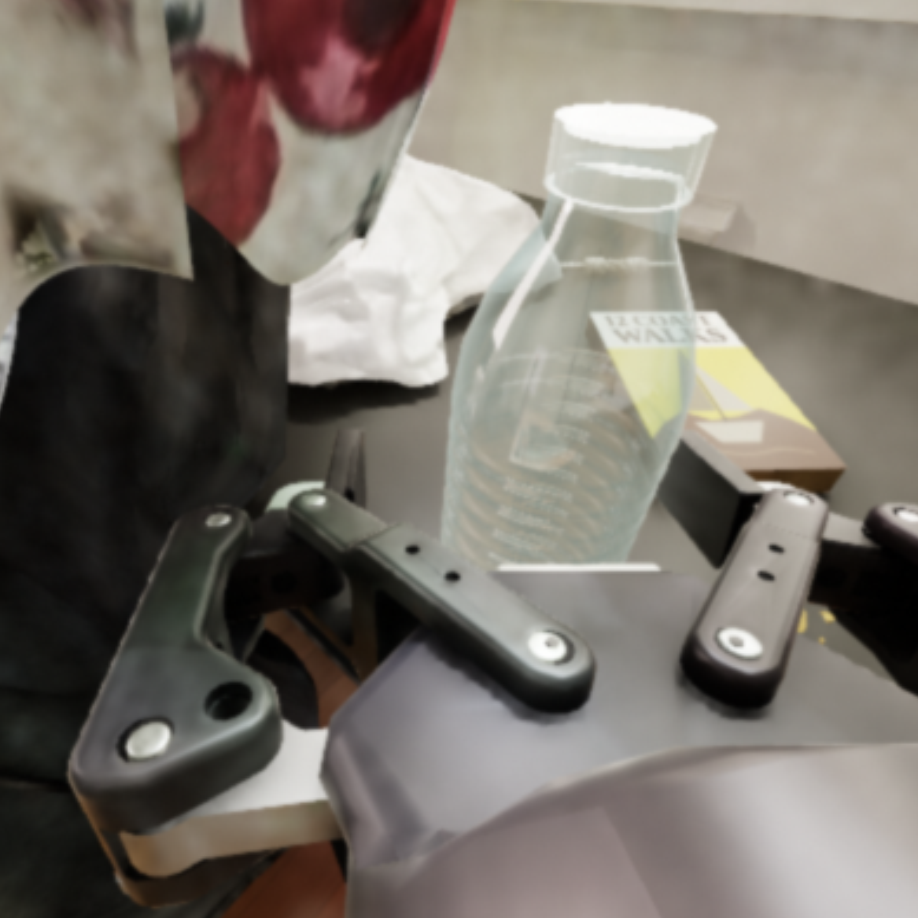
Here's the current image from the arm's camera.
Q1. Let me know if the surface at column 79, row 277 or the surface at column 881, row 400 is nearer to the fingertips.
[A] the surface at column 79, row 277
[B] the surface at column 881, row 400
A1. A

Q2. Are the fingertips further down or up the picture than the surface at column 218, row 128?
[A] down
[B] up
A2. A

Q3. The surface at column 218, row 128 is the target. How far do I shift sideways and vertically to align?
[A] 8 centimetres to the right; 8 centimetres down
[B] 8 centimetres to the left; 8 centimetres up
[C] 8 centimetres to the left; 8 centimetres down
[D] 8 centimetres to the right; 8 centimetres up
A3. B

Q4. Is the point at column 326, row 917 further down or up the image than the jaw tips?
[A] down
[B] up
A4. A

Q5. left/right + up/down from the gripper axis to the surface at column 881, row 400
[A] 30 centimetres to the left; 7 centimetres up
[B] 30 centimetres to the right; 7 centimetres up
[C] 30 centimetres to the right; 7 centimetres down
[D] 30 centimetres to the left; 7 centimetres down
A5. C

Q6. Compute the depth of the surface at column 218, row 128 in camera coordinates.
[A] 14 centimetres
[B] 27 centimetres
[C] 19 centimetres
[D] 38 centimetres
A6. A

